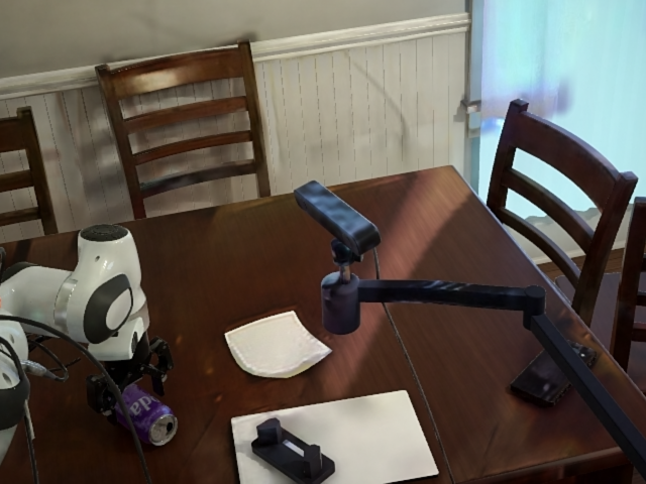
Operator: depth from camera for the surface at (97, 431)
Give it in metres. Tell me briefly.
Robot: In camera coordinates, the surface at (97, 431) has a depth of 1.58 metres.
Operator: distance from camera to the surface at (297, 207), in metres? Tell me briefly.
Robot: The depth of the surface at (297, 207) is 2.17 metres.
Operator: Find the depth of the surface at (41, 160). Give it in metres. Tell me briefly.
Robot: The range from the camera to the surface at (41, 160) is 2.30 metres.
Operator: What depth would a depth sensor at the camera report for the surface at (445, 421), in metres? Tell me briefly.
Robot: Measured from the camera, the surface at (445, 421) is 1.54 metres away.
